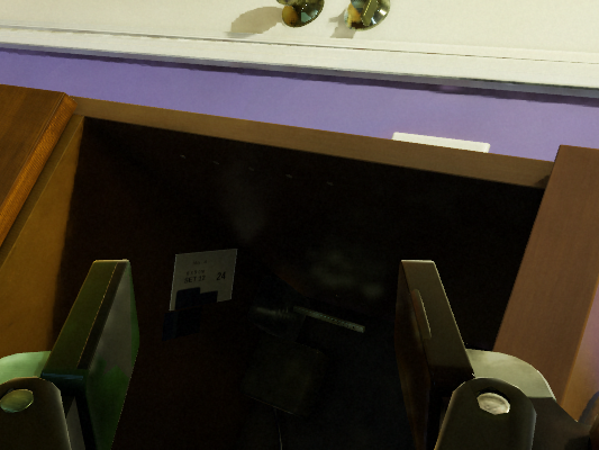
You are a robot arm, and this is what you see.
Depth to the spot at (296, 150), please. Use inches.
16.8 inches

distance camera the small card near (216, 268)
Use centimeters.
69.4 centimeters

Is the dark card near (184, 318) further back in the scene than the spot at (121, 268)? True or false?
true

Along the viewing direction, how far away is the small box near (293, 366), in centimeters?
74.5 centimeters

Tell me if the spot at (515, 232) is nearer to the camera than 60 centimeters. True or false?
true

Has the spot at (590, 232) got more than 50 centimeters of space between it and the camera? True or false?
false

